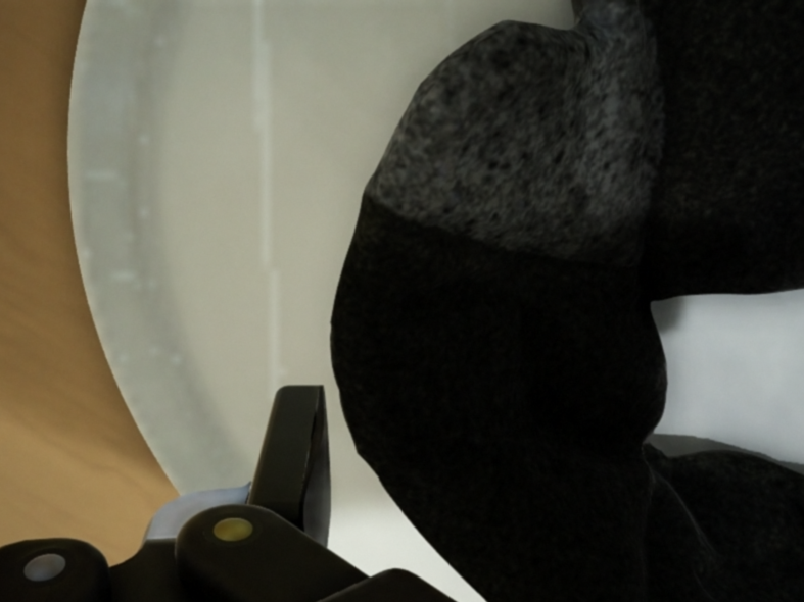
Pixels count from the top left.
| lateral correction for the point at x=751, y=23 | right |
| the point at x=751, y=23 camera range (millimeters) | 170 |
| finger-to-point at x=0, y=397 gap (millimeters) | 194 |
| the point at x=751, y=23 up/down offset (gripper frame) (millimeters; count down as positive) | -57 |
